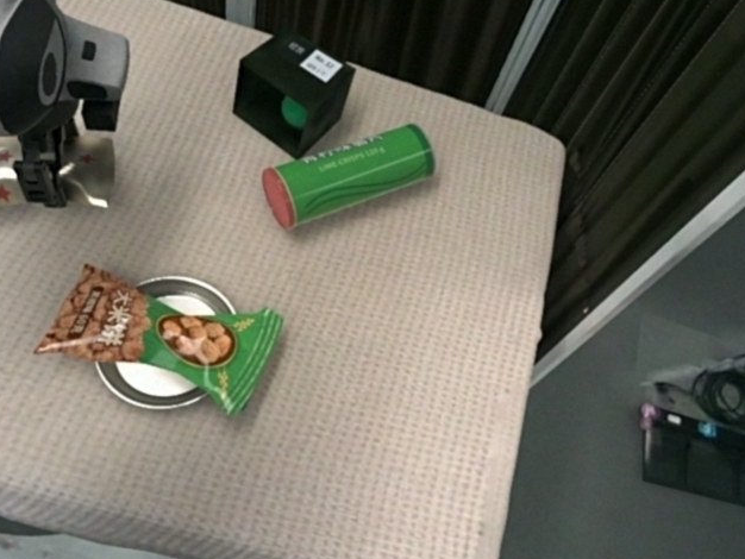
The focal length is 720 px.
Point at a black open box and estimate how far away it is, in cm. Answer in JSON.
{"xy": [287, 51], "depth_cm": 85.0}
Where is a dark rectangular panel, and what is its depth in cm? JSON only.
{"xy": [713, 469], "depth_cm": 153.3}
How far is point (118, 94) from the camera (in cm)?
63.8
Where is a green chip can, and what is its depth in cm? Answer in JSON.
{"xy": [326, 171], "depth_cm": 80.0}
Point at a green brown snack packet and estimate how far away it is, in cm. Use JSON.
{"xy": [111, 321], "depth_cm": 68.8}
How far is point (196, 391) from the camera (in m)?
0.715
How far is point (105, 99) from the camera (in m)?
0.641
